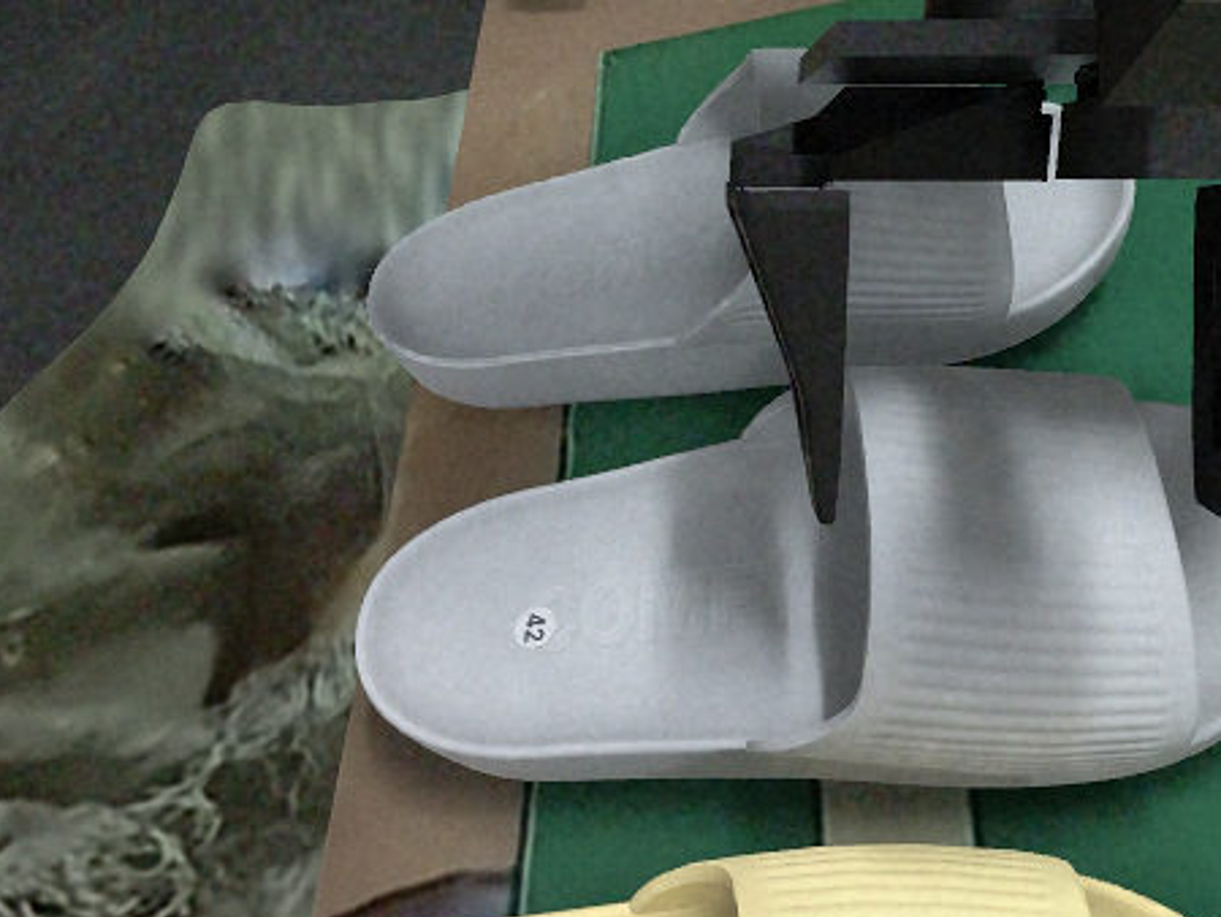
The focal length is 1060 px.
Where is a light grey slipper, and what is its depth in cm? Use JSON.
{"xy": [894, 644], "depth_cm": 23.0}
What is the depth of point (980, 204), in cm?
31.3
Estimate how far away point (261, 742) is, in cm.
52.3
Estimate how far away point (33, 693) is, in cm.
49.3
